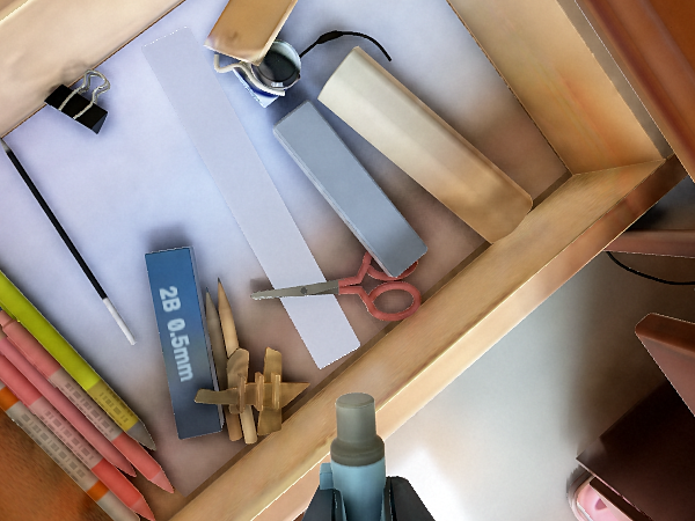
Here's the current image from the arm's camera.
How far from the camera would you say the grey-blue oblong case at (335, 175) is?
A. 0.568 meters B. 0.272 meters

B

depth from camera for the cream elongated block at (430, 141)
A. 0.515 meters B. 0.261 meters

B

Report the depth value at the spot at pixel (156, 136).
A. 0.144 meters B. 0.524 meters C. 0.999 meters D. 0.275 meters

D

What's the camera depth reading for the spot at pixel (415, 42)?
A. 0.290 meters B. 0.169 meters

A

